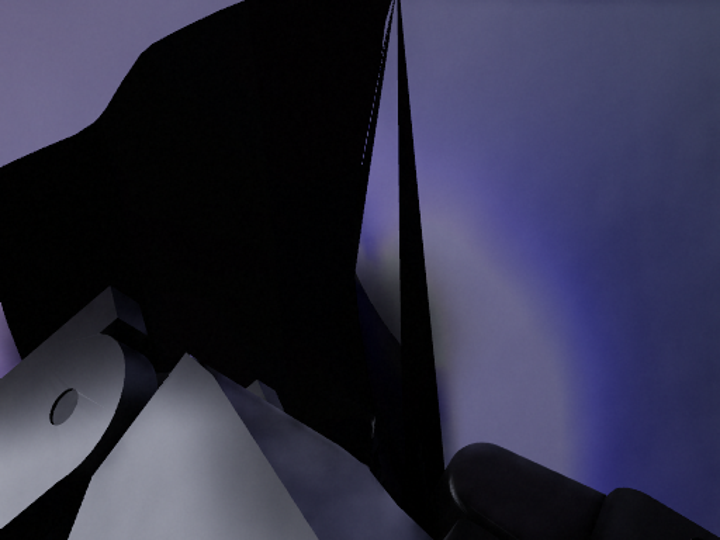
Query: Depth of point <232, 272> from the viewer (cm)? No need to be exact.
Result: roughly 13 centimetres
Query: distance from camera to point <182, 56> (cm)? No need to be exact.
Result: roughly 11 centimetres
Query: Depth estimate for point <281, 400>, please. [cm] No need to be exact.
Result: roughly 14 centimetres
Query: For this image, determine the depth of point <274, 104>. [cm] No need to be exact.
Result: roughly 11 centimetres
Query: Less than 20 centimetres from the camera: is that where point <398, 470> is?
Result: no
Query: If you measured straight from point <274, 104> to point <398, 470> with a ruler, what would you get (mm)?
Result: roughly 172 millimetres
